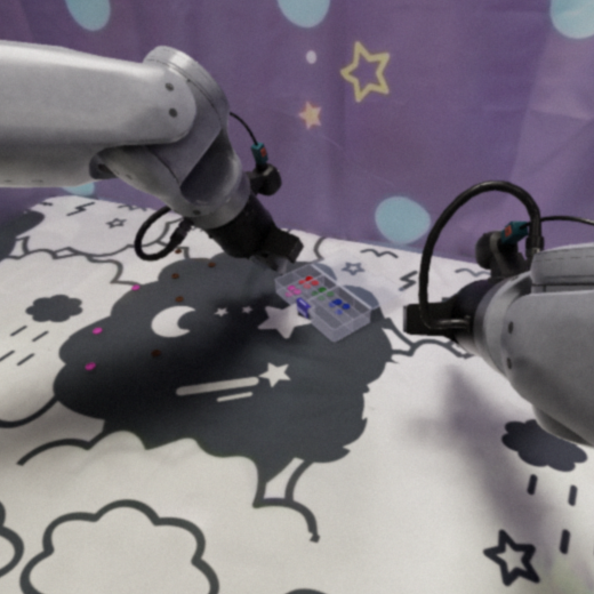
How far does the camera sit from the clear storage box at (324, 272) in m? ~0.629 m.
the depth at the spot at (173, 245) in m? ~0.430 m.
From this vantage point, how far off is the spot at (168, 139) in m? ~0.333 m.
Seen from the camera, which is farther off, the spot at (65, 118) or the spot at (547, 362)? The spot at (65, 118).
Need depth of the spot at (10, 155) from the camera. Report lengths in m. ~0.300 m.
